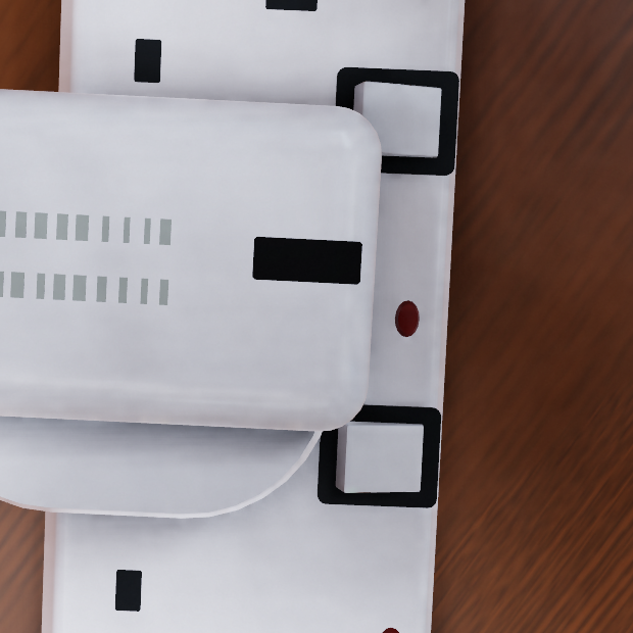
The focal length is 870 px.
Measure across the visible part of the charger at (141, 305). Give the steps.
Real size ≈ 5.5 cm
Edges: (131, 515), (152, 97)
Size in pixels = √((152 - 131)² + (515 - 97)²) = 419 px
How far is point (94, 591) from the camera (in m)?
0.14
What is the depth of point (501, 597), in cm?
17.1
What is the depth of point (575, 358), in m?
0.17
